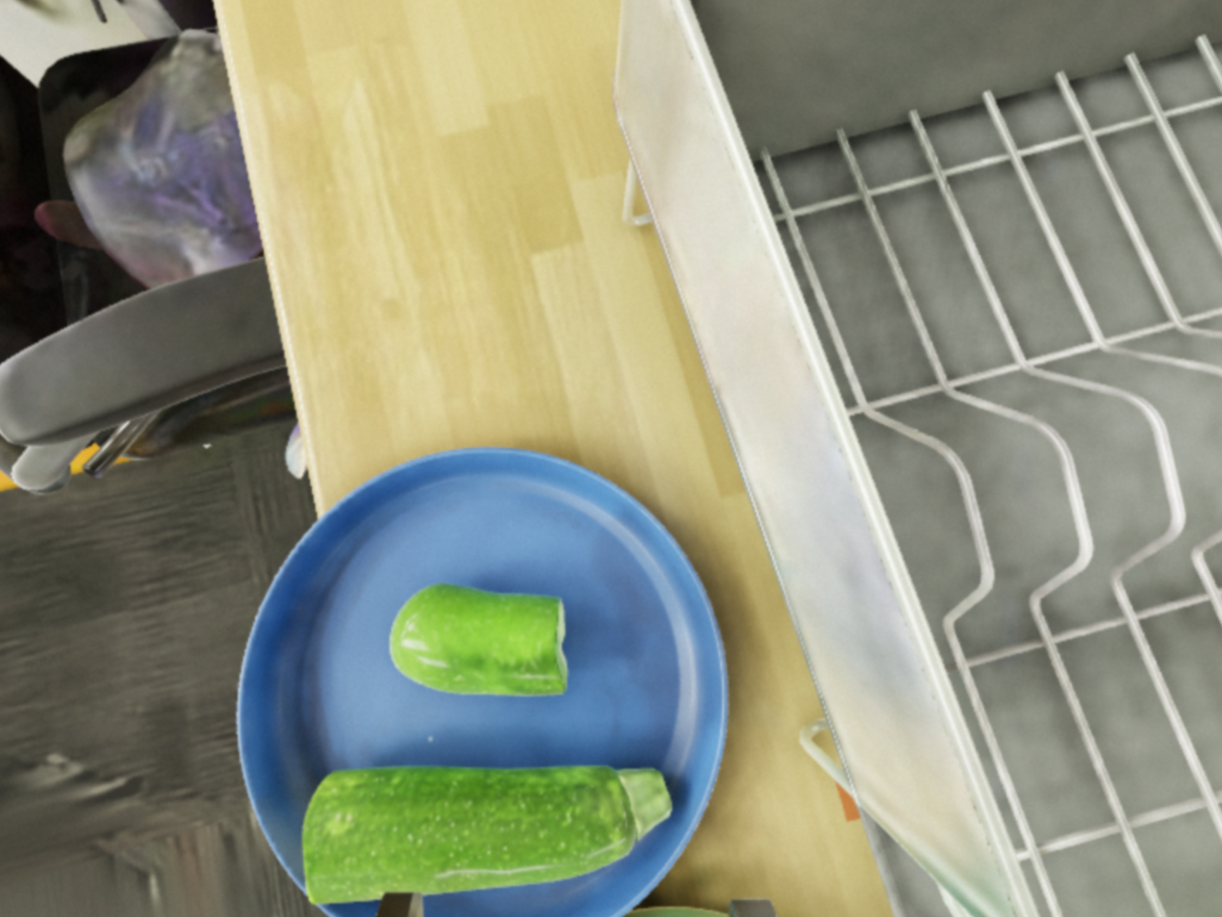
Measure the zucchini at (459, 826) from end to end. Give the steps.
Real span ≈ 12.7 cm
Opposite edges: (301, 839), (670, 810)
Apparent span = √((670 - 301)² + (839 - 810)²) = 370 px
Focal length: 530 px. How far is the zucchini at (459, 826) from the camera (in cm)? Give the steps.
Distance = focal length × real span / apparent span = 530 × 12.7 / 370 = 18.2 cm
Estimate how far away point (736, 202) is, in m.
0.13
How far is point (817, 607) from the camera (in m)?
0.15
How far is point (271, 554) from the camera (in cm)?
97.5
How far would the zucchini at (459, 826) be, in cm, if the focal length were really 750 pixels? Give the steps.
Distance = focal length × real span / apparent span = 750 × 12.7 / 370 = 25.7 cm
